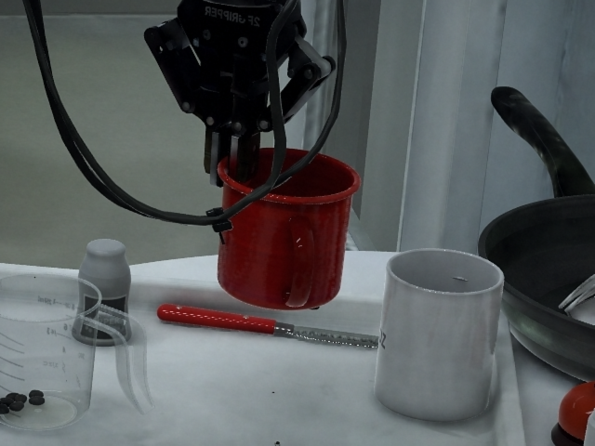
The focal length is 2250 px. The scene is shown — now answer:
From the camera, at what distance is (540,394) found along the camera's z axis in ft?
5.25

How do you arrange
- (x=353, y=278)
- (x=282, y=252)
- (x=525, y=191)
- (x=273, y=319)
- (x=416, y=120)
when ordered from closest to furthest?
(x=282, y=252) → (x=273, y=319) → (x=353, y=278) → (x=416, y=120) → (x=525, y=191)

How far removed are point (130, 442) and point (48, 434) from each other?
2.12 inches

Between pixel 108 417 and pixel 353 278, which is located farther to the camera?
pixel 353 278

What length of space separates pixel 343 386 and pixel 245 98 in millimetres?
267

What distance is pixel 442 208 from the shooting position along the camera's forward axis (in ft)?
7.77

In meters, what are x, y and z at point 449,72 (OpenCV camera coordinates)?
(0.158, -0.156, 2.346)

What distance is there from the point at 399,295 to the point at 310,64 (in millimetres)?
212

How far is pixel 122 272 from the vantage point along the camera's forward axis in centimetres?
159.3

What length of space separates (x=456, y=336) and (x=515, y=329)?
0.15 metres

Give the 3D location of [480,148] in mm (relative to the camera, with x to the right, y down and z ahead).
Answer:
(190, -78, 2337)

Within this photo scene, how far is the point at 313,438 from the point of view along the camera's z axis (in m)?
1.50

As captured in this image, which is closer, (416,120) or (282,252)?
(282,252)

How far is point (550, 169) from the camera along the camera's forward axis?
1.87 m

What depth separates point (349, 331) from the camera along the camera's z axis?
5.453 feet

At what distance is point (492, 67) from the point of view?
90.80 inches

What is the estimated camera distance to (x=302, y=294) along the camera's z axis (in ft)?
4.51
